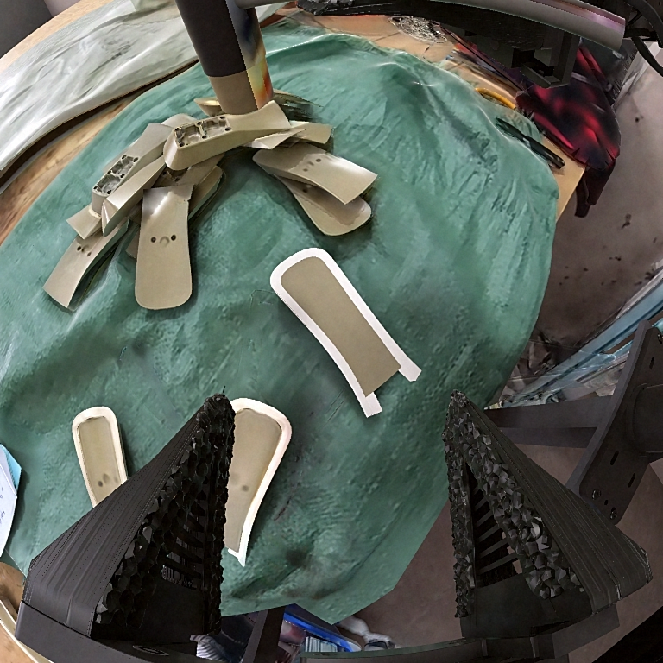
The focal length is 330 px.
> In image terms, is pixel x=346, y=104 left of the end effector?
No
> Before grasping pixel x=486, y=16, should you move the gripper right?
Yes
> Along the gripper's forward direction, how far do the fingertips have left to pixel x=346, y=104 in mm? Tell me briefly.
Roughly 328 mm ahead of the tips.
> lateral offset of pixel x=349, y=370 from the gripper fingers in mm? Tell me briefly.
That's 9 mm to the right.
